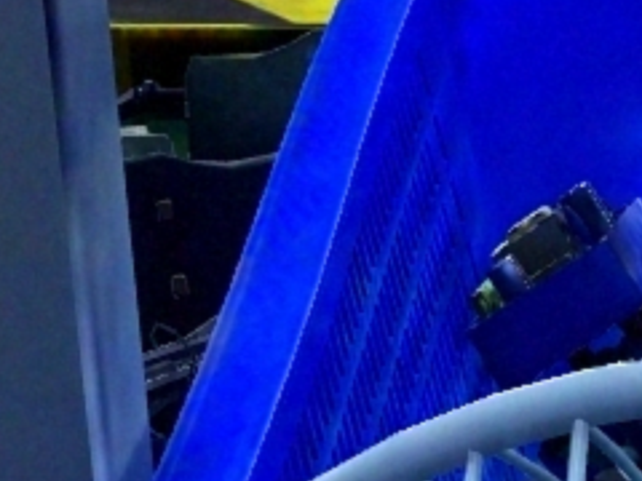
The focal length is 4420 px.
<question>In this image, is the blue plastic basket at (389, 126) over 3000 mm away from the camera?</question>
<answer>Nope.</answer>
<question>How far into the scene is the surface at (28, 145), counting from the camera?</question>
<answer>About 863 mm.</answer>
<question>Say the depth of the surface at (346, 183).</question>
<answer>About 1031 mm.</answer>
